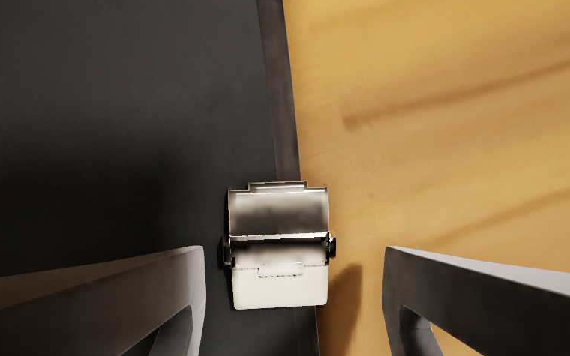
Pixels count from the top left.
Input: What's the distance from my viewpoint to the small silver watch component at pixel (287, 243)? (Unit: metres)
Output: Estimated at 0.101 m.
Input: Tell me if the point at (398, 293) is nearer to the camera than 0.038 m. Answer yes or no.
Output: no
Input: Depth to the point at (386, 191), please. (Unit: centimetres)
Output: About 10.9 cm from the camera.
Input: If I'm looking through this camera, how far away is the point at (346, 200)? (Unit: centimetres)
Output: Close to 10.9 cm.
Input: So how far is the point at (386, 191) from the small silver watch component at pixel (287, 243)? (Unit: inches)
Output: approx 1.1 in
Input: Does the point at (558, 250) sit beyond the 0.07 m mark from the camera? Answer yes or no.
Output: yes
